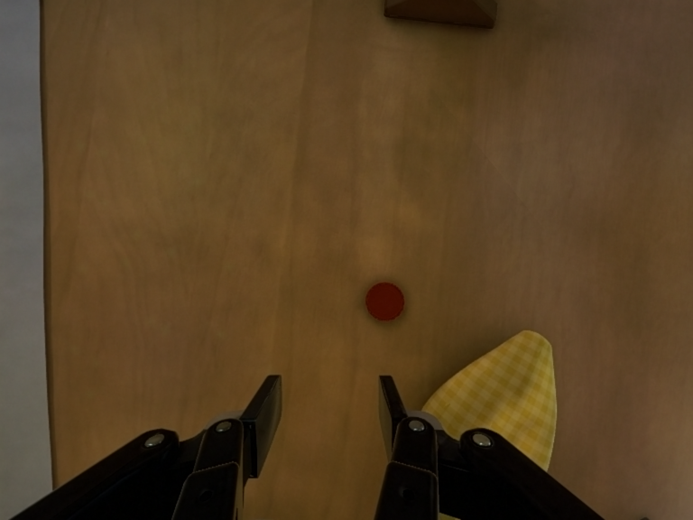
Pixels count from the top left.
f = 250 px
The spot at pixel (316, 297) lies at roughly 20.5 cm from the camera.
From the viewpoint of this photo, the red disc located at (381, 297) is 20.2 cm away.
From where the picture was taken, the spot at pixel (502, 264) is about 21.0 cm away.
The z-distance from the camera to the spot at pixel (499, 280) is 20.9 cm.
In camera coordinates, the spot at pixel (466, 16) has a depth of 20.5 cm.
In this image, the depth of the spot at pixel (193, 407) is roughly 20.1 cm.
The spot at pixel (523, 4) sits 21.4 cm from the camera.
